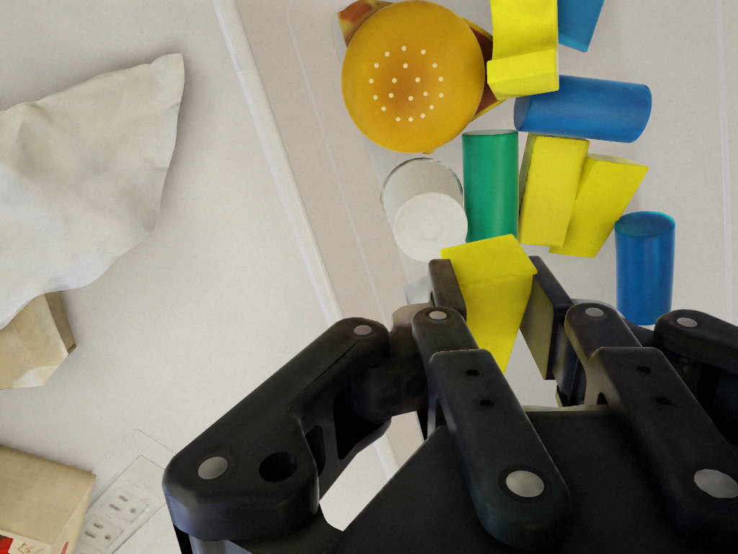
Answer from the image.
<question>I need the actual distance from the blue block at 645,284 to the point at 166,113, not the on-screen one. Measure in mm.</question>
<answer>274</answer>
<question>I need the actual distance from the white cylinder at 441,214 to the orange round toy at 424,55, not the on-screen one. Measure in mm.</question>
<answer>75</answer>
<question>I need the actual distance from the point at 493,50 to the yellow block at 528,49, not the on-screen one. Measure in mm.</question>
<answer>17</answer>
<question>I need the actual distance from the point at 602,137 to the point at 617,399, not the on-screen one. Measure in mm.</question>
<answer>221</answer>
